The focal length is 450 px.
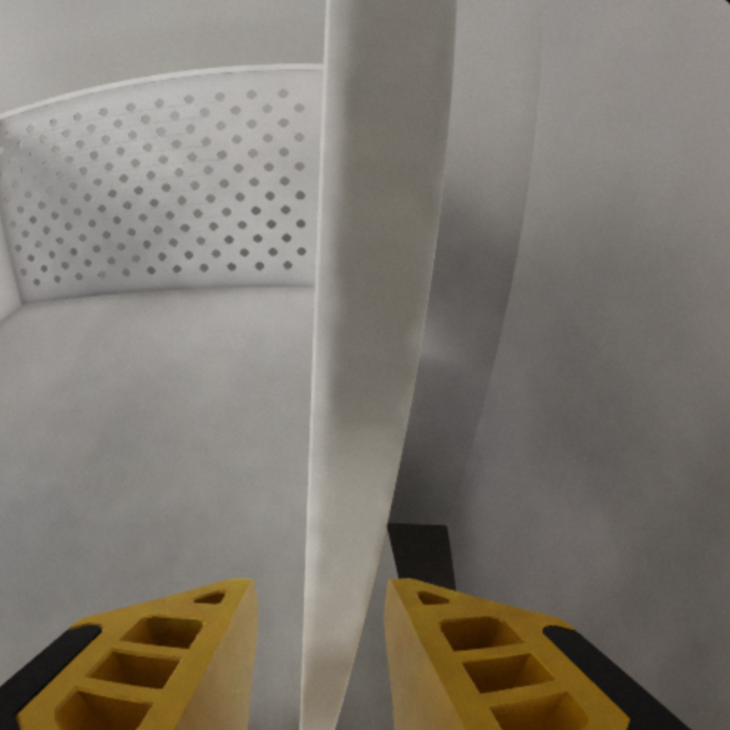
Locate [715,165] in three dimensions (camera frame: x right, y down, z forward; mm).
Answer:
(281, -171, 262)

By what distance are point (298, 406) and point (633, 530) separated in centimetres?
34.1

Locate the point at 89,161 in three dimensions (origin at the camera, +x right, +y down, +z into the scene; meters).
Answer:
(-0.232, -0.192, 0.318)

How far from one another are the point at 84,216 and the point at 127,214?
4.3 cm

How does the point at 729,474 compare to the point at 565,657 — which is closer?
the point at 565,657

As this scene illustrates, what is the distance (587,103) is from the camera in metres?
0.46

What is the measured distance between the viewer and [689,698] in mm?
210

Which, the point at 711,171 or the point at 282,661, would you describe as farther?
the point at 711,171

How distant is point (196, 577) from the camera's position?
13.3 centimetres

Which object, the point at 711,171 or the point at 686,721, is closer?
the point at 686,721

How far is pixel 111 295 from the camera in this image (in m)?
0.38

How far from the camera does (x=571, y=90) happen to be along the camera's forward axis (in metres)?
0.49

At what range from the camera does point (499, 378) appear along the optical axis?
806 mm

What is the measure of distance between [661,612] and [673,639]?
0.03 meters

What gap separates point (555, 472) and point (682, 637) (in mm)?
303

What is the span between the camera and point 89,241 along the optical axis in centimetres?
35.3

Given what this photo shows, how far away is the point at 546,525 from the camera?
542 mm
